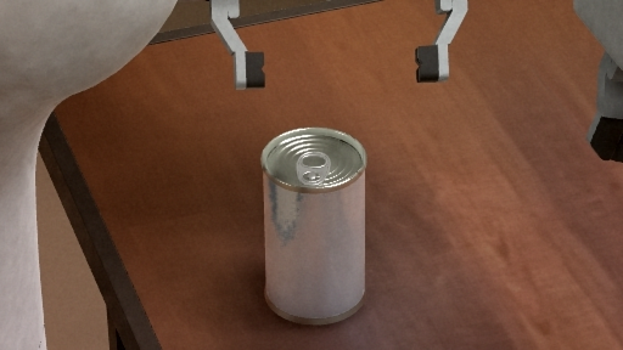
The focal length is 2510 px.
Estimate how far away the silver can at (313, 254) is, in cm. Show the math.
Real span ≈ 10.2 cm
Edge pixels: (313, 127), (313, 325)
Apparent span = 325 - 127 = 198 px
Distance = focal length · real span / apparent span = 2510 · 10.2 / 198 = 129.3 cm
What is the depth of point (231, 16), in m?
1.252
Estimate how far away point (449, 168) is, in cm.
141.0
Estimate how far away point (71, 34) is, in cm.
70.0
